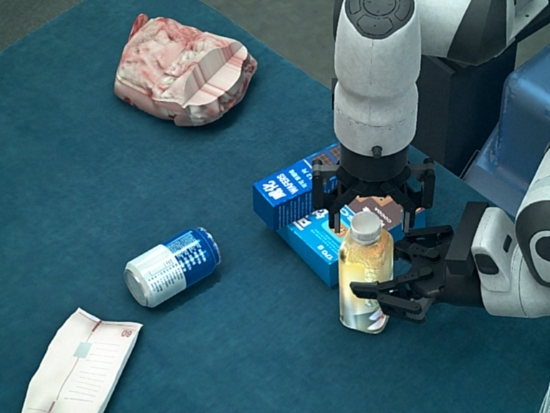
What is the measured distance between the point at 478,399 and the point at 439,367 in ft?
0.209

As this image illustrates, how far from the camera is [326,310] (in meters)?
1.798

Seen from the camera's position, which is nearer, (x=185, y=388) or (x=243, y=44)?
(x=185, y=388)

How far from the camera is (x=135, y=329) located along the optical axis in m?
1.763

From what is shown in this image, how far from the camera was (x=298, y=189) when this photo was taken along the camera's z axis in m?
1.811

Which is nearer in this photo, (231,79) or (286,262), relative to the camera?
(286,262)

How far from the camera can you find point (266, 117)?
6.665 feet

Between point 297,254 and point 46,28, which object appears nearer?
point 297,254

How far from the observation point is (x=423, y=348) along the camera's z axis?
5.756 ft

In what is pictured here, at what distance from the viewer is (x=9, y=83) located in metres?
2.096

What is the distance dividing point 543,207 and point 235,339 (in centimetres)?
45.7

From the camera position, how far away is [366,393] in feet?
5.621

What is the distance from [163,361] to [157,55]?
48.4 centimetres

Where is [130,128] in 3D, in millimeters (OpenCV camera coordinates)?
(-205, -110, 2025)

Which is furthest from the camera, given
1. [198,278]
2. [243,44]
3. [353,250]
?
[243,44]

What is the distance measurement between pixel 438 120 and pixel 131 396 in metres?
0.712

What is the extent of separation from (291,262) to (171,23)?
0.435m

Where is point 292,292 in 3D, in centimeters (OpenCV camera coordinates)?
(2.2, 10.9, 181.9)

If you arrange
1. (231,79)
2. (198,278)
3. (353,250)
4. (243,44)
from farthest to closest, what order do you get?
(243,44)
(231,79)
(198,278)
(353,250)

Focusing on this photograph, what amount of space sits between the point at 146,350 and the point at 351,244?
298 mm

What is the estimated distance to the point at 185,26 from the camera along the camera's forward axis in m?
2.074

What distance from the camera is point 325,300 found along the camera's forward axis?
1808 millimetres

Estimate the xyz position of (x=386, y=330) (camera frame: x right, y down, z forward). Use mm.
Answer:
(139, 155, 1774)
